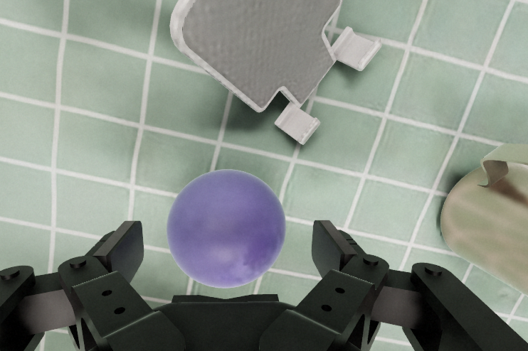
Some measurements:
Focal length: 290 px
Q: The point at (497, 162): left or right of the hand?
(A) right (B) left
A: A
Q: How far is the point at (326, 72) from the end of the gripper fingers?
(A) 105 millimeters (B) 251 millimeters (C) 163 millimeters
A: A
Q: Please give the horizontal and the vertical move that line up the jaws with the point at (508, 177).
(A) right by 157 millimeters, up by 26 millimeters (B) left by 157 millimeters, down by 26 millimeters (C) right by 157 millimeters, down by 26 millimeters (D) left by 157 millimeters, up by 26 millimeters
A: A
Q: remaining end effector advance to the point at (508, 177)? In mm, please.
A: 14 millimeters
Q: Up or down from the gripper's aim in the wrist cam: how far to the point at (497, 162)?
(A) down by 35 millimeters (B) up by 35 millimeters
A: B
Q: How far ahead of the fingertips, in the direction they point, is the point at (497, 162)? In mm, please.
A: 7 millimeters
